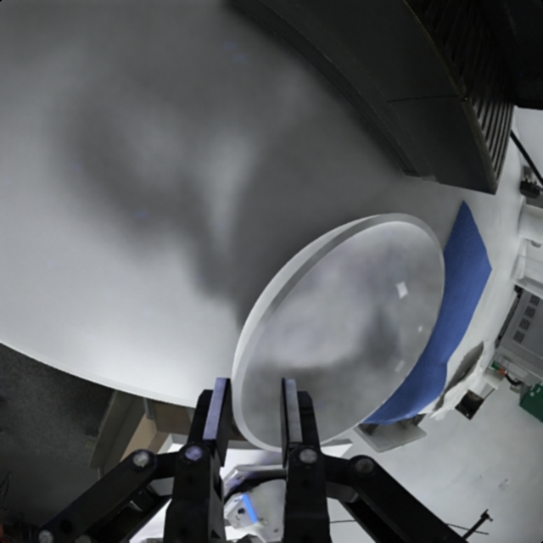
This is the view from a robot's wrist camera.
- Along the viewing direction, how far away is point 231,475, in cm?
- About 45.6cm
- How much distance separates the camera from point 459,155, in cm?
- About 10.2cm
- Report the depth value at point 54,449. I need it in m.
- About 0.953m
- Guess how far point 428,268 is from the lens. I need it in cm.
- About 15.6cm
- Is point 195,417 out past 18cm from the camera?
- No
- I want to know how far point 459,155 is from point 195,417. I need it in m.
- About 0.174m
